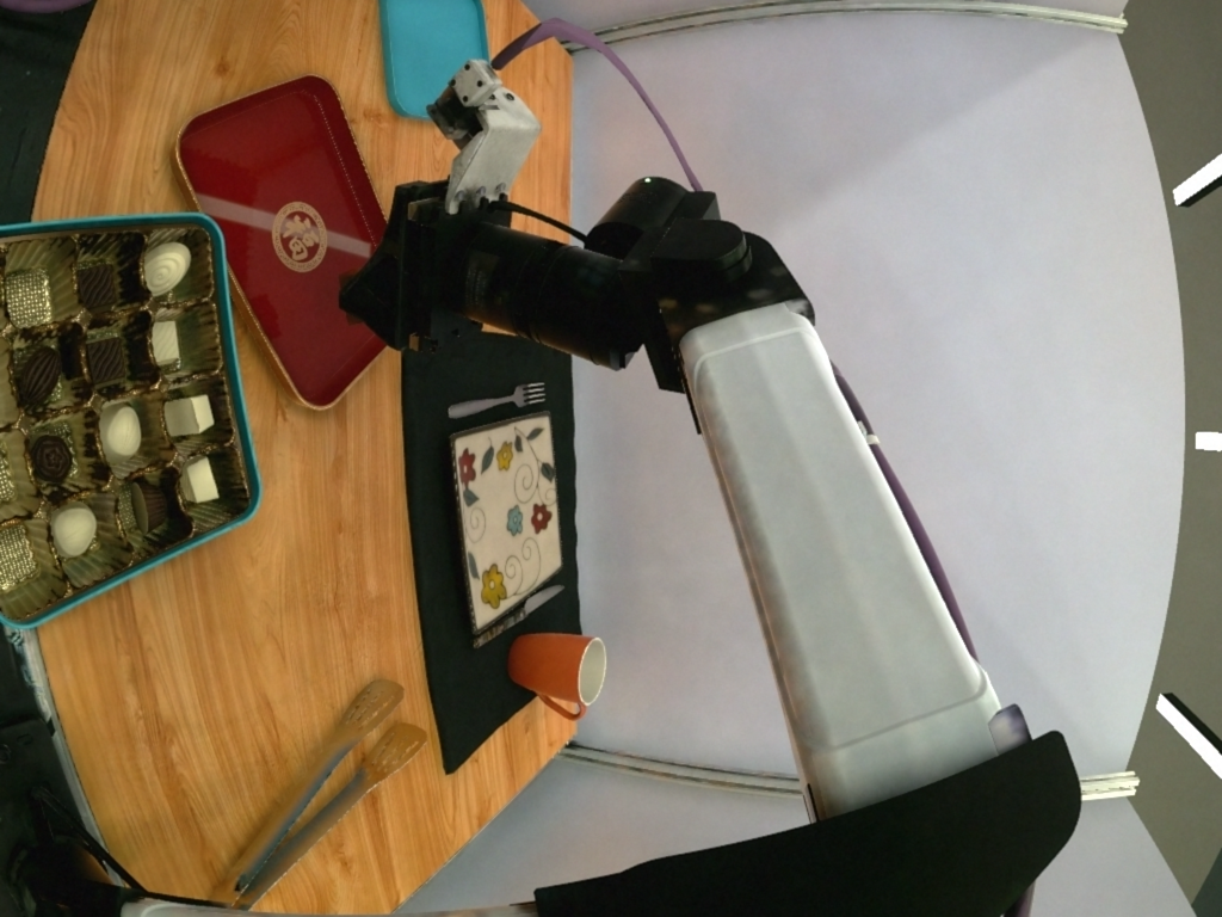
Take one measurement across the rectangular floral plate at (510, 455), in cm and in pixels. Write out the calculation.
Physical size ~ 21.5 cm
Edge pixels: (499, 421), (516, 606)
Size in the image = sqrt((516 - 499)**2 + (606 - 421)**2) = 186 px
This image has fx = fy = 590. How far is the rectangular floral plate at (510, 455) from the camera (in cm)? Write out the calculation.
Depth = focal length * physical size / size in the image = 590 * 21.5 / 186 = 68.2 cm
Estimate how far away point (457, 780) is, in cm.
58.3
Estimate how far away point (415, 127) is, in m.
0.500
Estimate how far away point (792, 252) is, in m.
0.760
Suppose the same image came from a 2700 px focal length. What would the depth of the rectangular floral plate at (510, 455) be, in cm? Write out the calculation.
Depth = focal length * physical size / size in the image = 2700 * 21.5 / 186 = 312.1 cm
